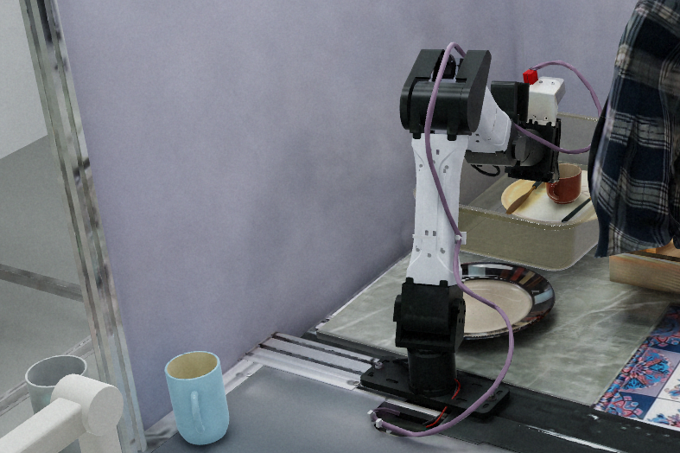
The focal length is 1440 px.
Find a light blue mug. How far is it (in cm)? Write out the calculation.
Location: (200, 419)
Edge pixels: (189, 351), (207, 443)
Size in the image = √((207 − 189)² + (443 − 351)²) = 94 px
Actual size ≈ 12.1 cm
Distance from the camera = focal length × actual size / size in the image = 1440 × 12.1 / 94 = 185.4 cm
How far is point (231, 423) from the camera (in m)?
1.912
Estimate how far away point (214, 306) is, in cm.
199.1
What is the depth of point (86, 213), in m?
1.702
